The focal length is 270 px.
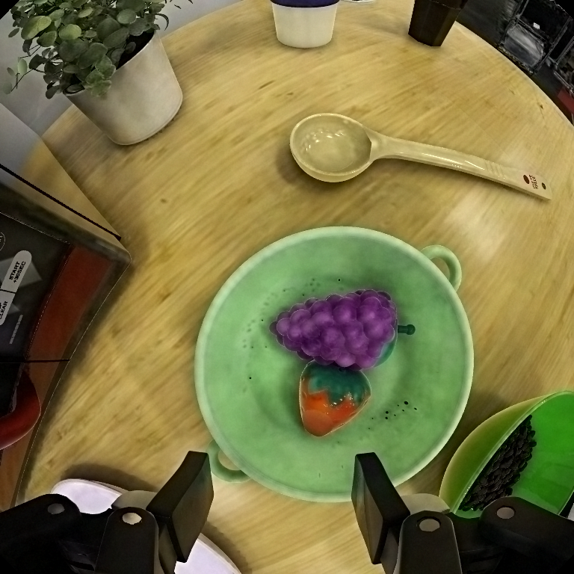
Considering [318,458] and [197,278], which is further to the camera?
[197,278]

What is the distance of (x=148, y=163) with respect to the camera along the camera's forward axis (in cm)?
21.4

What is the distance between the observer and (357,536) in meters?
0.158

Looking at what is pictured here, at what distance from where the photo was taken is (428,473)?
16.4 centimetres

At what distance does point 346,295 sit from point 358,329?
2.4 centimetres

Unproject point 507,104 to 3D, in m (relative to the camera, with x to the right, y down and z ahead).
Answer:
(0.294, -0.244, 0.214)

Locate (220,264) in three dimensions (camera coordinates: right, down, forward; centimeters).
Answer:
(-4.9, -1.6, 19.6)

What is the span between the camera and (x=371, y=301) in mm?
143

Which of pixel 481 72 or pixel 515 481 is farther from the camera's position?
pixel 481 72

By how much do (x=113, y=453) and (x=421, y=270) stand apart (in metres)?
0.285

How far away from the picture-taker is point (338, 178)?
0.588 feet

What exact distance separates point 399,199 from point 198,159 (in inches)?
6.86

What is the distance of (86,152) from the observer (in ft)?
0.733

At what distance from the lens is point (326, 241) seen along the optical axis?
149 millimetres

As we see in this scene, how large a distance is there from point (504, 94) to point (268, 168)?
358 mm

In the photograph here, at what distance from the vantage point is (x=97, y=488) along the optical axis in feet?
0.549
